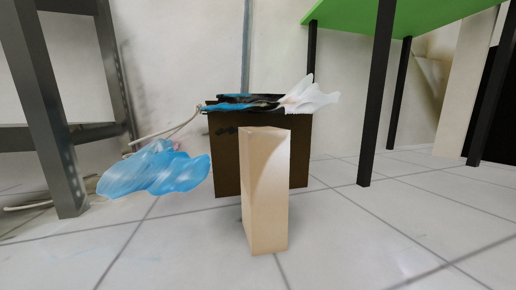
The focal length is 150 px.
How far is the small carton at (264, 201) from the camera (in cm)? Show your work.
True size ≈ 24.6 cm
Edge pixels: (264, 125), (264, 254)
Apparent size = 254 - 125 = 129 px
Depth = focal length * true size / apparent size = 150 * 24.6 / 129 = 28.6 cm
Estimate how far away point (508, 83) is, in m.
0.73
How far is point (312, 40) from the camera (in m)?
0.77
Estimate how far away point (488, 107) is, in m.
0.67
